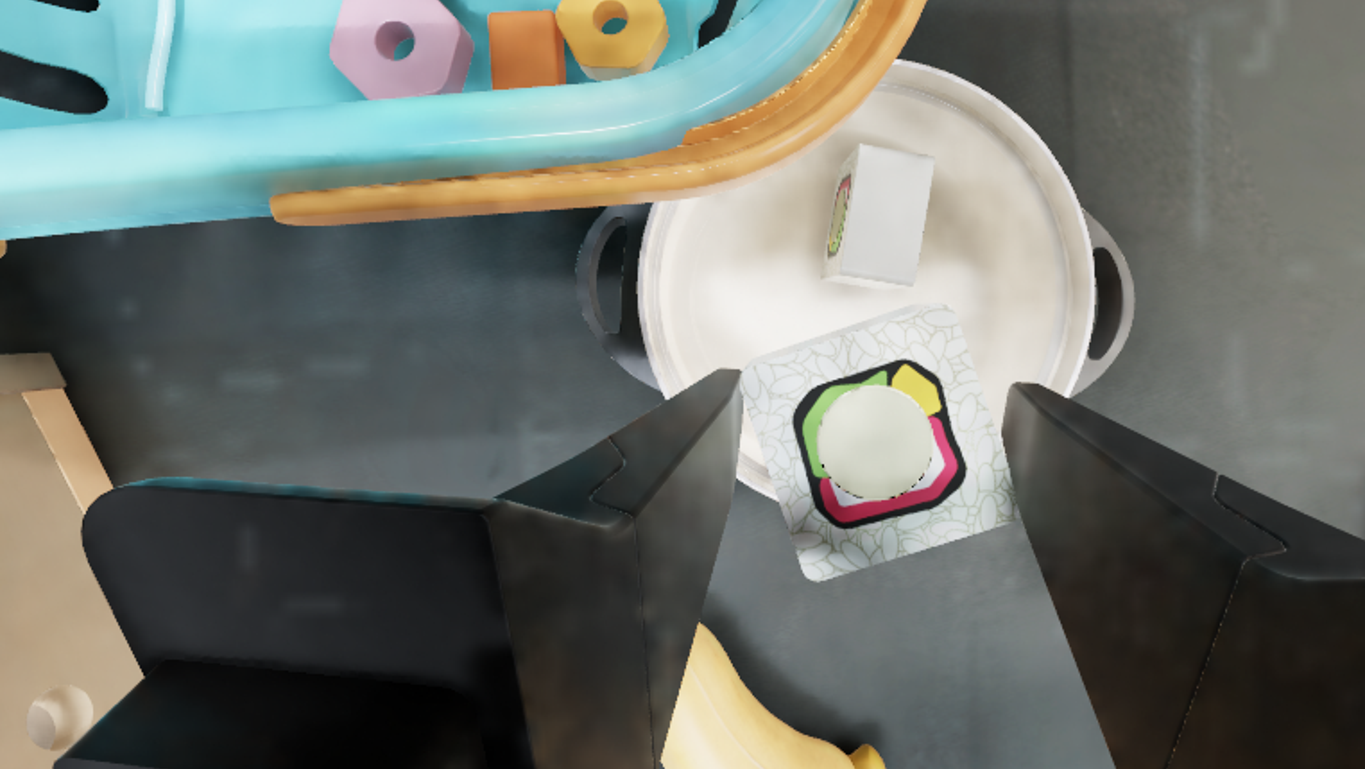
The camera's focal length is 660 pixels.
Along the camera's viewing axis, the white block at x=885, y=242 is 7.1 in out.
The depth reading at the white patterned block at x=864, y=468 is 4.1 in.
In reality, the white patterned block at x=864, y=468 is 1.4 in wide.
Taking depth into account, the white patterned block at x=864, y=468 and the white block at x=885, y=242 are 3.6 in apart.
